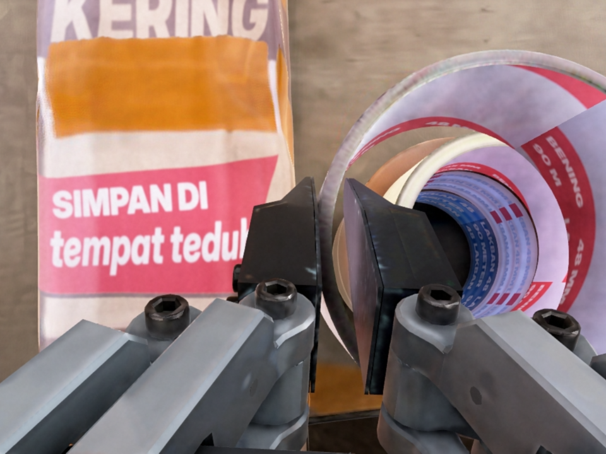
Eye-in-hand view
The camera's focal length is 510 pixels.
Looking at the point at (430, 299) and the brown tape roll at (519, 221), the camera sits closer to the point at (430, 299).
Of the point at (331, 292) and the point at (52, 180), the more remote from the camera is the point at (52, 180).
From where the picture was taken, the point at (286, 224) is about 0.088 metres away.
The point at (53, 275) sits 0.215 metres from the camera.
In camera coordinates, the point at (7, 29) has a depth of 0.344 metres.
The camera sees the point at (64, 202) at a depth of 0.219 metres.
